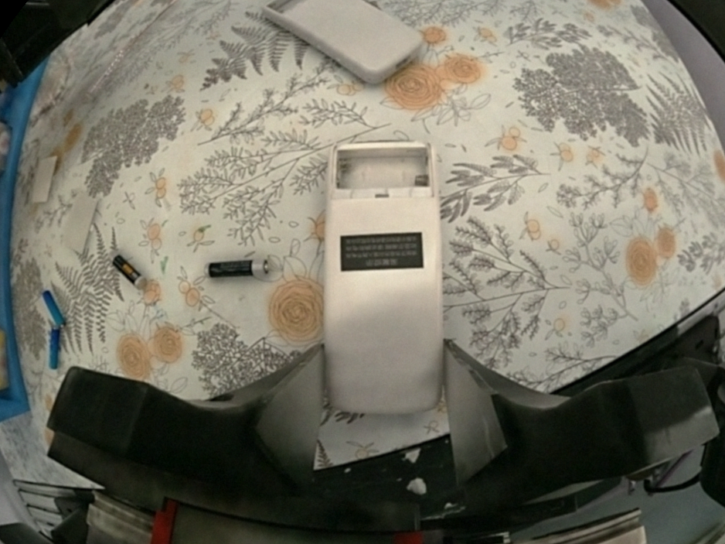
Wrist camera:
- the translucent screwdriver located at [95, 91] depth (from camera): 172 mm
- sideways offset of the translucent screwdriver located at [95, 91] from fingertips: 282 mm to the left
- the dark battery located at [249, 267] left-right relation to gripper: Left
